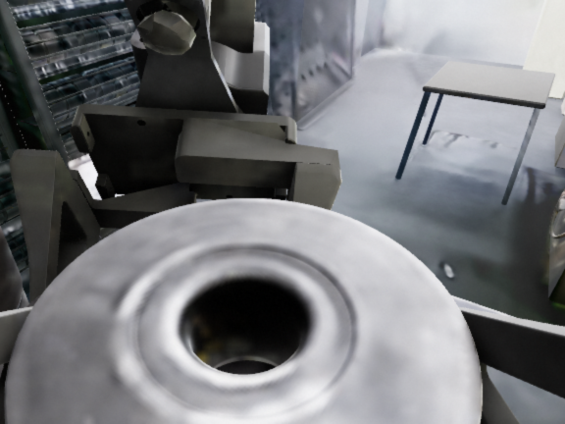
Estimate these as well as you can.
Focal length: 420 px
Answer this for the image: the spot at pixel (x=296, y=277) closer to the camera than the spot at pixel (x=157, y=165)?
Yes.

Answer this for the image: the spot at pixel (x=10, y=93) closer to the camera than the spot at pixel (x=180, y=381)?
No.

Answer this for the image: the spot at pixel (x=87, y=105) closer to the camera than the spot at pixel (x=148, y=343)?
No.

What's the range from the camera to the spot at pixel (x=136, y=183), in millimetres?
229 mm.

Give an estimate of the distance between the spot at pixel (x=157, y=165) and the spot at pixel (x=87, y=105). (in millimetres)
45 mm.

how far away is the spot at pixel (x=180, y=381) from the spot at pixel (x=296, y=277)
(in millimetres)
38 mm.

